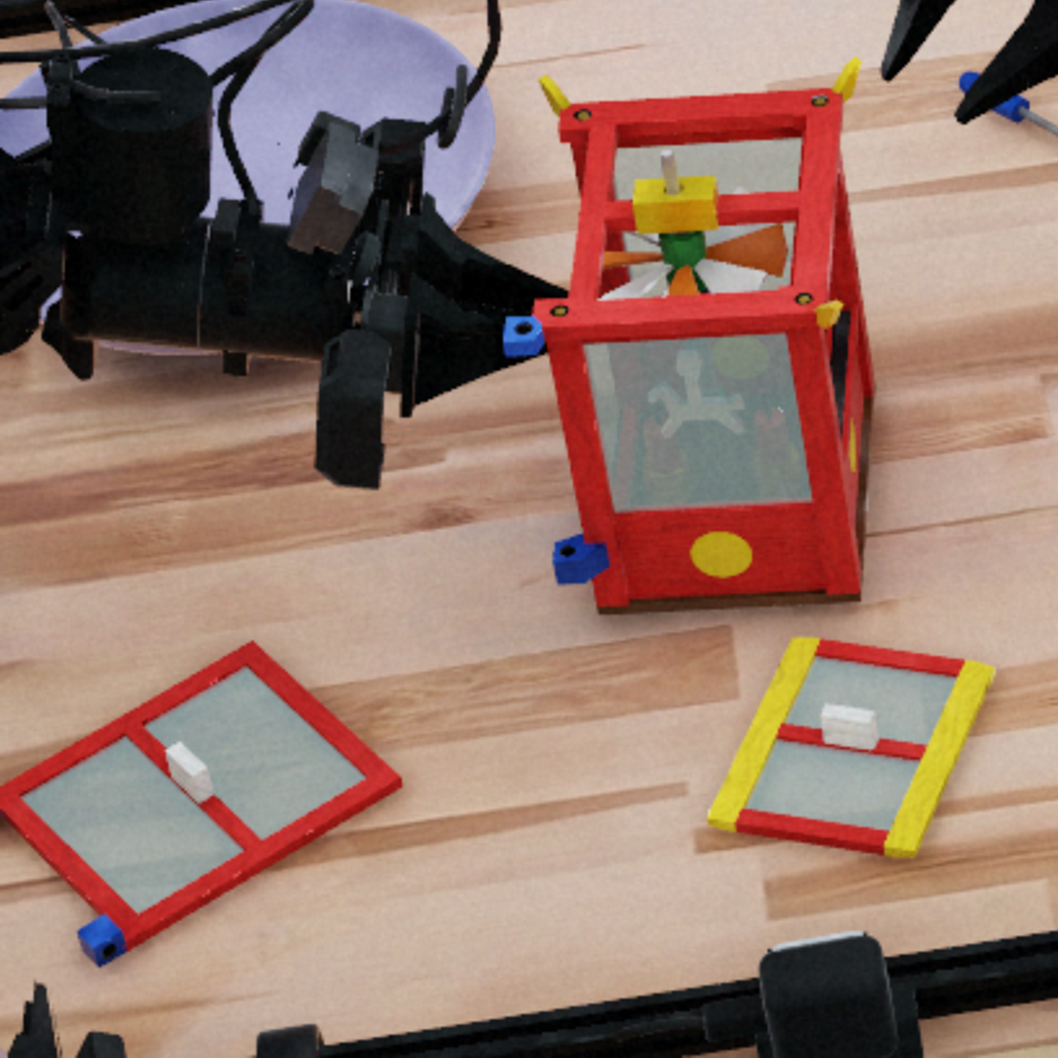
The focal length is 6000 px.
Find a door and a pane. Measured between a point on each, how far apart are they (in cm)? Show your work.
Door: at (136, 857), depth ≈ 247.6 cm
Pane: at (880, 735), depth ≈ 248.8 cm
Difference across the image ≈ 31.1 cm
Depth difference = 248.8 - 247.6 = 1.2 cm
Total distance = √(difference across the image² + depth difference²) = √(31.1² + 1.2²) = 31.1 cm
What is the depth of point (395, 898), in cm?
244.9
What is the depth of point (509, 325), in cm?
245.6
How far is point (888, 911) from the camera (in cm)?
241.6
